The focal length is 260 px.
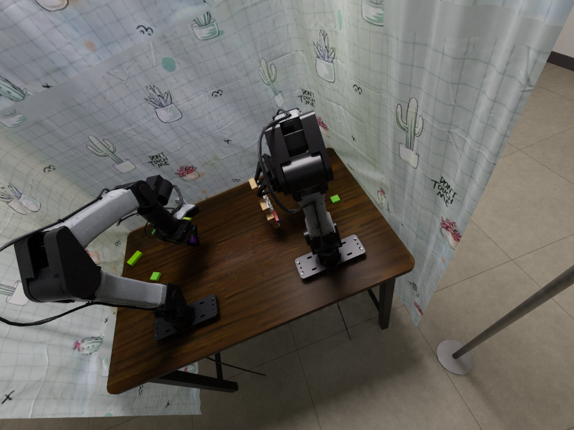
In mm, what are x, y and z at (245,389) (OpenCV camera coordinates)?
(-209, 877, 1285)

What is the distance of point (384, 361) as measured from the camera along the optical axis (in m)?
1.20

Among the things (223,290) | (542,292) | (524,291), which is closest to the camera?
(542,292)

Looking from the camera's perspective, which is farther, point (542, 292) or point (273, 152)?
point (542, 292)

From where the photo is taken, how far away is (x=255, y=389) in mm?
1275

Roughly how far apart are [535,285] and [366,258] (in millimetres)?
1086

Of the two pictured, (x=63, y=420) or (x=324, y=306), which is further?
(x=63, y=420)

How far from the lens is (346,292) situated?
70.0cm

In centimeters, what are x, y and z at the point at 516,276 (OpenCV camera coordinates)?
(113.4, 30.3, 126.1)

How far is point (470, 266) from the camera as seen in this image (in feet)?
4.41

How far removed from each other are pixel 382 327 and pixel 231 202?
0.93 m

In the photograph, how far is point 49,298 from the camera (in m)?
0.44

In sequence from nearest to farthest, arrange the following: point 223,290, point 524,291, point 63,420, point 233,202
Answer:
point 223,290
point 233,202
point 524,291
point 63,420

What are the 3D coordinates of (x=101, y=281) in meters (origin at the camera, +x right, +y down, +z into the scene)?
(-0.343, 0.123, 0.478)

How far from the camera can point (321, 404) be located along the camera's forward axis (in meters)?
1.17

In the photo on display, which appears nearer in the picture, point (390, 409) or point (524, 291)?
point (390, 409)

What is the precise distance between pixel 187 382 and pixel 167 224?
2.046 feet

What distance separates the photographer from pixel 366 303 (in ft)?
4.50

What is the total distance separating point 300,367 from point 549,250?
1390 millimetres

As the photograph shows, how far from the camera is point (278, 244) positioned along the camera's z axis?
0.85 meters

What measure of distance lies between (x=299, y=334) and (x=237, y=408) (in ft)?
1.49

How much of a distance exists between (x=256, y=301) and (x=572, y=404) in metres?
1.27

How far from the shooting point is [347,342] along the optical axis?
1289 mm
